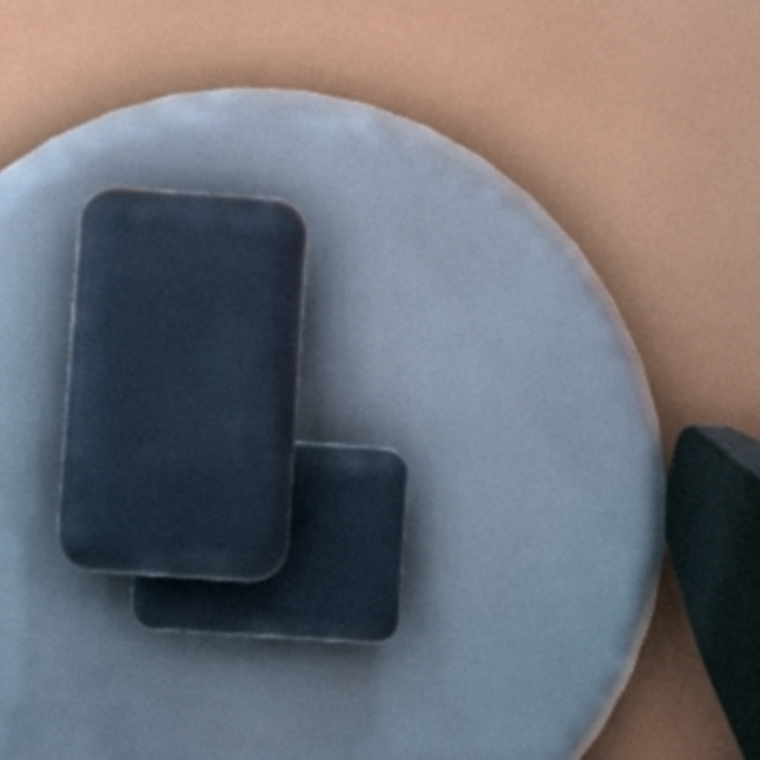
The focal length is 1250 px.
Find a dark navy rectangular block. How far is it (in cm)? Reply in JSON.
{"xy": [188, 457], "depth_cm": 9.4}
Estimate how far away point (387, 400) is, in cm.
10.7
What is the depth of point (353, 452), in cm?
10.1
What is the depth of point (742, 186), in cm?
12.1
